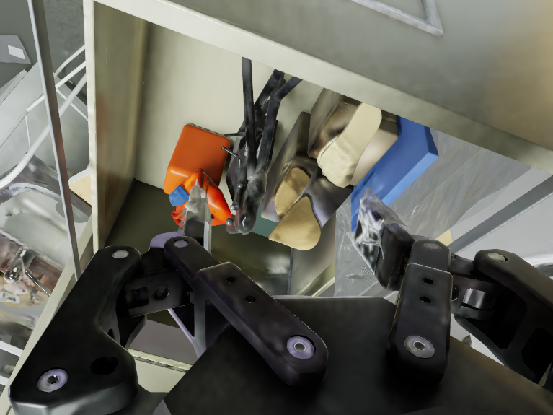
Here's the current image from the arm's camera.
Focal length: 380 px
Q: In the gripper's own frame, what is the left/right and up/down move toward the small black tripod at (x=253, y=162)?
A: 0.4 centimeters to the right; 3.2 centimeters down
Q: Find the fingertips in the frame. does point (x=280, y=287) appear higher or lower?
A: lower
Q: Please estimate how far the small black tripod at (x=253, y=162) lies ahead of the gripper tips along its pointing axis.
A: 18.4 centimeters
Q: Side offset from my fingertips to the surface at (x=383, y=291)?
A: 13.3 centimeters to the right
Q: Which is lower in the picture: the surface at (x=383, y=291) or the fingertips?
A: the surface at (x=383, y=291)
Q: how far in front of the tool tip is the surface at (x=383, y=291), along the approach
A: 14.0 centimeters
